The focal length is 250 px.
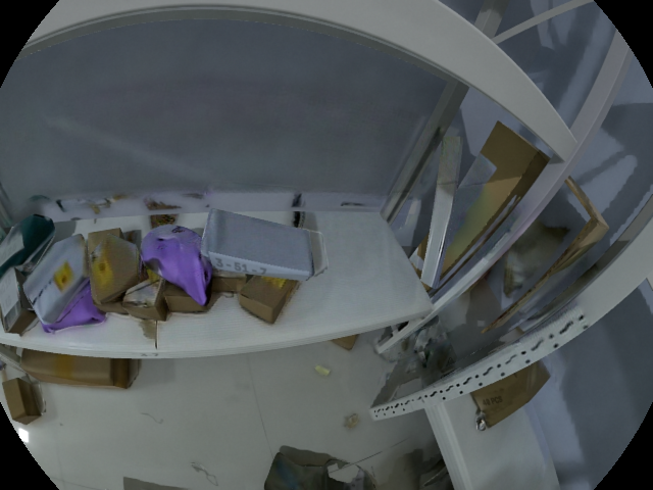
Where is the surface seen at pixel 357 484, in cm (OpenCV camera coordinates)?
(9.9, 76.3, 53.1)

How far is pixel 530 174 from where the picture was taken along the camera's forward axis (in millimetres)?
442

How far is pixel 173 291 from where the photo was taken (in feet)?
1.373

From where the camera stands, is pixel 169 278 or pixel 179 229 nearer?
pixel 169 278

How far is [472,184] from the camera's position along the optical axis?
596 mm

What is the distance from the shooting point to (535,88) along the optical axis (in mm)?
167

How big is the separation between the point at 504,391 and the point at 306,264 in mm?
584

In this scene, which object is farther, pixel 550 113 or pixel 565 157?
pixel 565 157

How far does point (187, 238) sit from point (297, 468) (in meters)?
0.687

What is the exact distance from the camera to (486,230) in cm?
58.2

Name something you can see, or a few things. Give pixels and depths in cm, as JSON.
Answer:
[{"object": "purple bag parcel", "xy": [173, 259], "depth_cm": 43.3}, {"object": "brown parcel", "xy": [118, 274], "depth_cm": 35.6}, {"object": "small brown carton", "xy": [258, 301], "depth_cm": 46.7}, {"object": "grey parcel", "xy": [55, 296], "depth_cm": 29.2}]

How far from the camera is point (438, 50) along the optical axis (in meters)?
0.133

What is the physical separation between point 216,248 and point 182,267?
8.1cm

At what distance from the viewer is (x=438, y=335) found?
1.030 metres

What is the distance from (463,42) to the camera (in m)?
0.127

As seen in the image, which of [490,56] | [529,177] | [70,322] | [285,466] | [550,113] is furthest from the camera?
[285,466]

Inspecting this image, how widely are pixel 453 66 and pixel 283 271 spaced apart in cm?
42.5

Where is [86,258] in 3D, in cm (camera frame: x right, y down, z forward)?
(-54.6, 3.1, 38.0)
